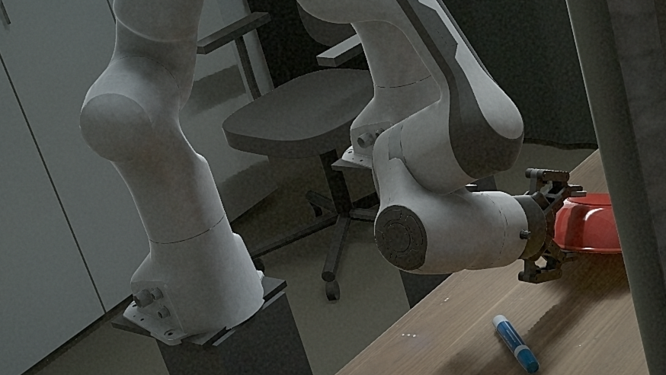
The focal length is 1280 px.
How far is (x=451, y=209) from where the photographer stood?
1.361 metres

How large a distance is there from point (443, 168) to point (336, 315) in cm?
220.5

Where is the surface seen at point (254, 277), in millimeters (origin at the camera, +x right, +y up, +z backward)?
(-110, -128, -1810)

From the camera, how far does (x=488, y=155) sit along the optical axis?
4.350 ft

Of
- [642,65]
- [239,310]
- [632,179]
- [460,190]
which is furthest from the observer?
[239,310]

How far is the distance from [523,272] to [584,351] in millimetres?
123

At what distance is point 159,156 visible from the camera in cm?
163.8

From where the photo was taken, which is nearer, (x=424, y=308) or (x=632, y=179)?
(x=632, y=179)

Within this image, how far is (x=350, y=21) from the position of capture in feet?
4.645

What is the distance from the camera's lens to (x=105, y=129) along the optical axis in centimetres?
157.5

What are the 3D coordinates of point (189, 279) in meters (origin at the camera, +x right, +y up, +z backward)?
(-0.194, -0.124, -1.736)

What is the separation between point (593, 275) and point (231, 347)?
50.2cm

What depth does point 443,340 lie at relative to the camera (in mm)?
1578

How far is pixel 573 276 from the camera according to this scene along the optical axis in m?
1.630

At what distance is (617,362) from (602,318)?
98 mm

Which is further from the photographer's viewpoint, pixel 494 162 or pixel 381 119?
pixel 381 119

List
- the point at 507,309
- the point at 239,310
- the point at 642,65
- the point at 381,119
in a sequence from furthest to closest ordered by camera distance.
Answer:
the point at 381,119 → the point at 239,310 → the point at 507,309 → the point at 642,65

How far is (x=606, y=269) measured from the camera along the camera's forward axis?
1622 mm

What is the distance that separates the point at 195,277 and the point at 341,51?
1680 millimetres

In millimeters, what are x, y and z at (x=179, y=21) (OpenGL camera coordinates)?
(-190, 205, -1595)

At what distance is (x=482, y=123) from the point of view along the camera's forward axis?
1.319 m

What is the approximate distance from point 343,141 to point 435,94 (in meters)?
1.442
